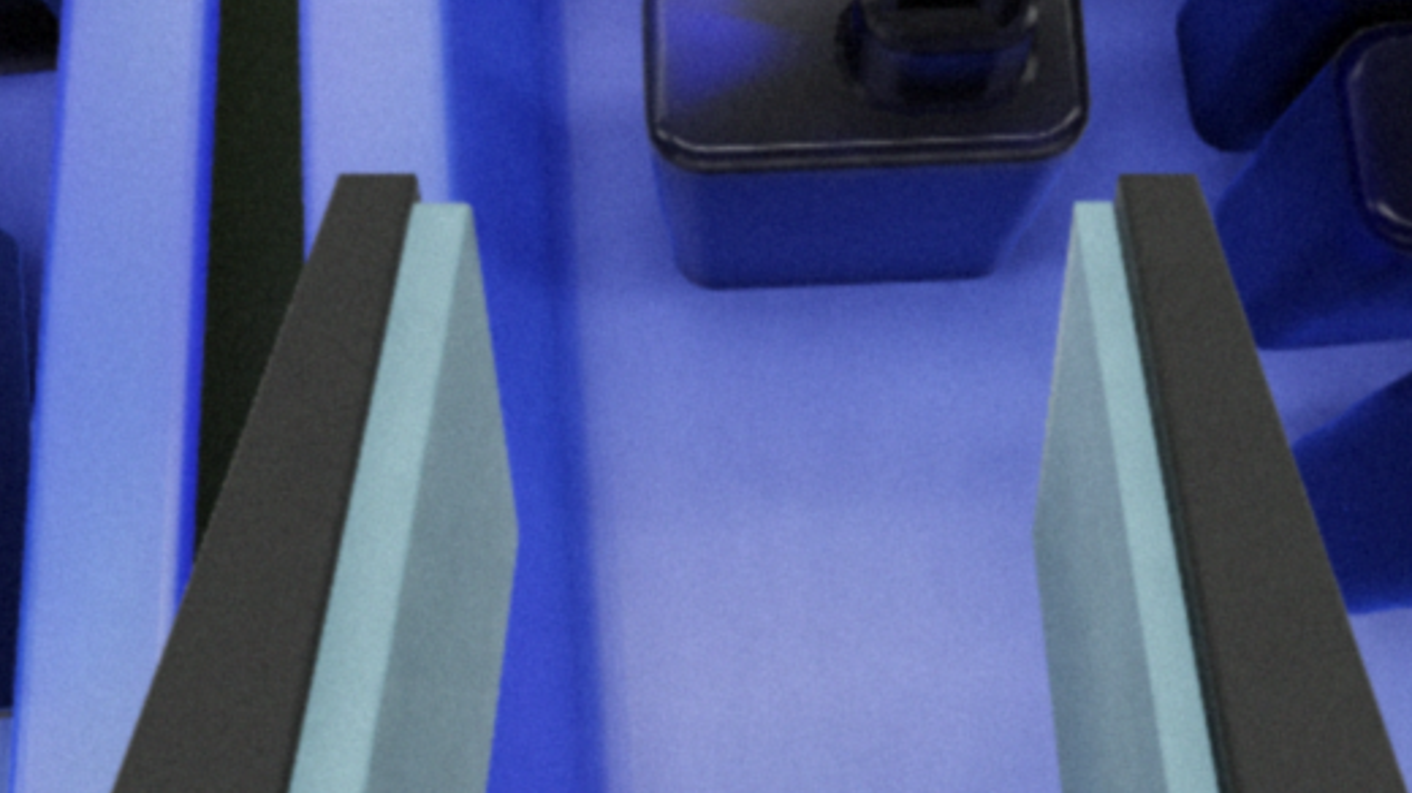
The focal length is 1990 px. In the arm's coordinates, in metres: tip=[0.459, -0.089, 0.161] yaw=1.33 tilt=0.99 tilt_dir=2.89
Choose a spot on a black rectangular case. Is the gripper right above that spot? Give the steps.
Black rectangular case: pixel (883, 50)
Where the gripper would land: (762, 554)
Offset right in the picture ~ 0.010 m
Offset up in the picture ~ 0.039 m
Picture right, in the arm's axes = (cos(yaw), sin(yaw)) = (cos(1.33), sin(1.33)) = (0.238, 0.971)
Picture up, in the arm's axes = (-sin(yaw), cos(yaw)) = (-0.971, 0.238)
Move = offset right * picture right + offset up * picture up = 0.010 * (0.238, 0.971) + 0.039 * (-0.971, 0.238) = (-0.035, 0.019) m
Target = tip + move = (0.459, -0.089) + (-0.035, 0.019) = (0.424, -0.070) m
Length of the move = sqrt((-0.035)**2 + 0.019**2) = 0.040 m
Lined up (within 0.02 m)? 0.040 >= 0.02, so no
